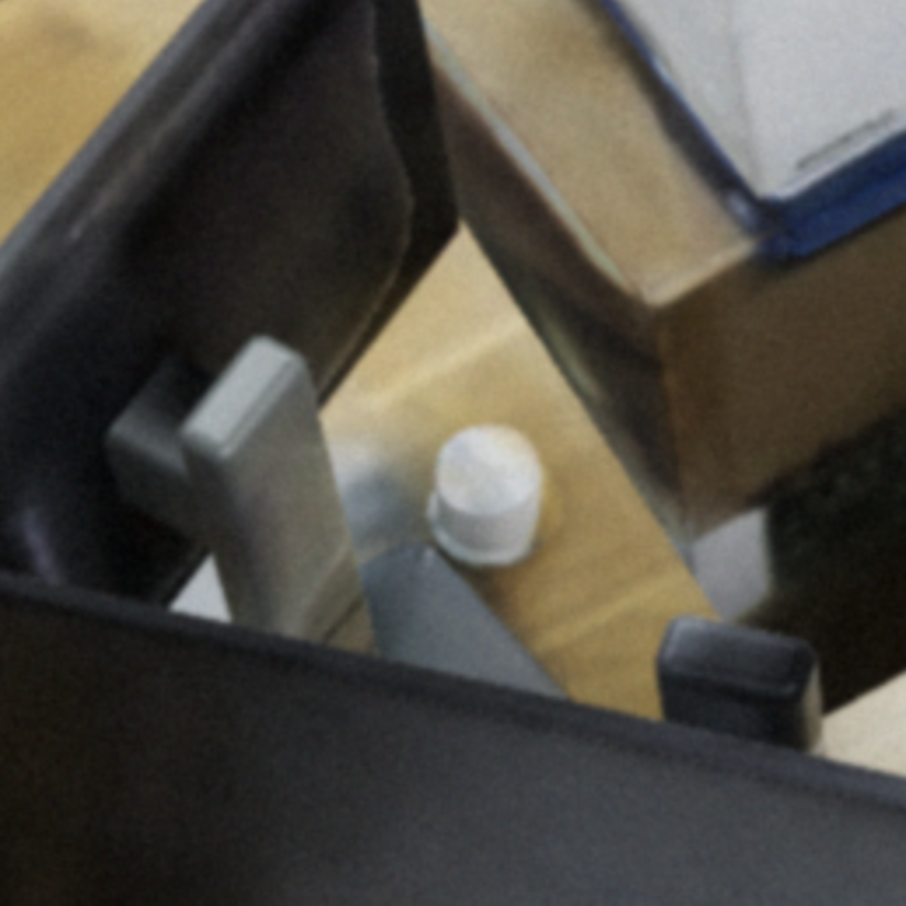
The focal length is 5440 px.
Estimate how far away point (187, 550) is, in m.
2.612
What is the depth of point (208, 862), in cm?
238.1
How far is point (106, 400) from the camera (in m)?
2.455
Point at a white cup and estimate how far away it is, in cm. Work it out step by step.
Pixel: (498, 473)
Endpoints: (456, 434), (520, 562)
Apparent size = sqrt((520 - 456)**2 + (562 - 434)**2) = 143 px
Actual size ~ 7.4 cm
Distance = focal length * actual size / apparent size = 5440 * 7.4 / 143 = 281.5 cm
